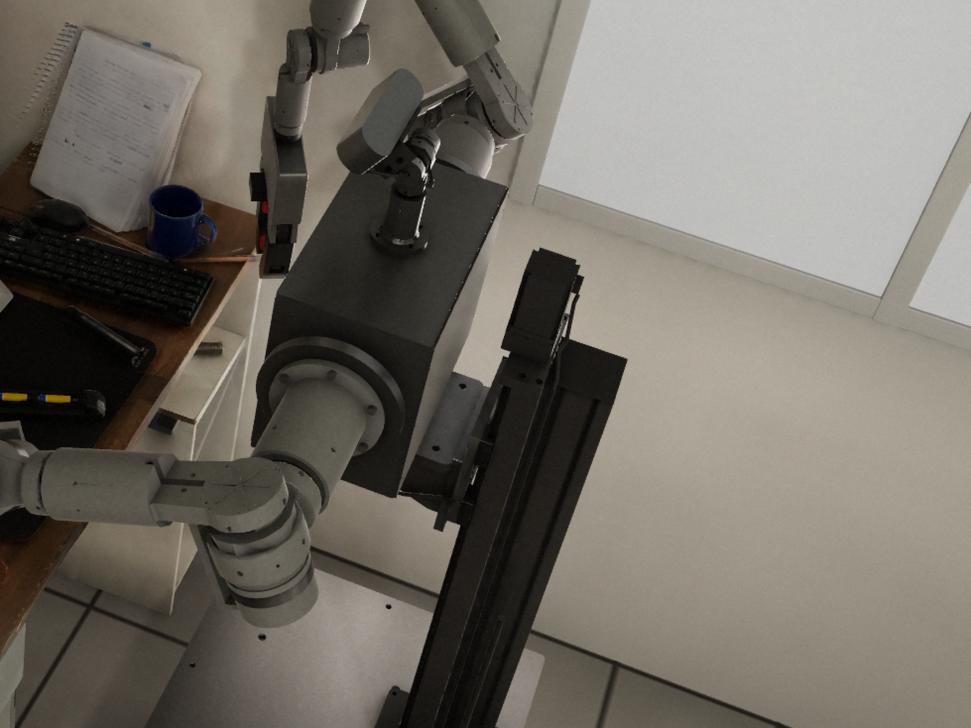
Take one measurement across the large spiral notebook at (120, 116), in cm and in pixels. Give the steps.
Real span ≈ 29.8 cm
Opposite edges: (86, 214), (147, 42)
Span in pixels = √((147 − 86)² + (214 − 42)²) = 182 px
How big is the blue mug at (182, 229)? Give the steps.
Real span ≈ 11.5 cm
Opposite edges: (182, 185), (182, 256)
Span in pixels = 256 − 185 = 71 px
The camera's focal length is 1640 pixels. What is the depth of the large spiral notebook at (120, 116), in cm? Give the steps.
Depth = focal length × real span / span in pixels = 1640 × 29.8 / 182 = 268.5 cm
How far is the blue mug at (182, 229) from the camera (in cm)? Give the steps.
Depth = focal length × real span / span in pixels = 1640 × 11.5 / 71 = 265.6 cm
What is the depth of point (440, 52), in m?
2.44
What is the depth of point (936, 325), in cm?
239.9
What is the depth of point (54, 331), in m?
2.45
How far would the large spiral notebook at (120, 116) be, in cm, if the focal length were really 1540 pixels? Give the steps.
Depth = focal length × real span / span in pixels = 1540 × 29.8 / 182 = 252.2 cm
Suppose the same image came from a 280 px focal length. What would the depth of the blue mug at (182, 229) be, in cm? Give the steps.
Depth = focal length × real span / span in pixels = 280 × 11.5 / 71 = 45.4 cm
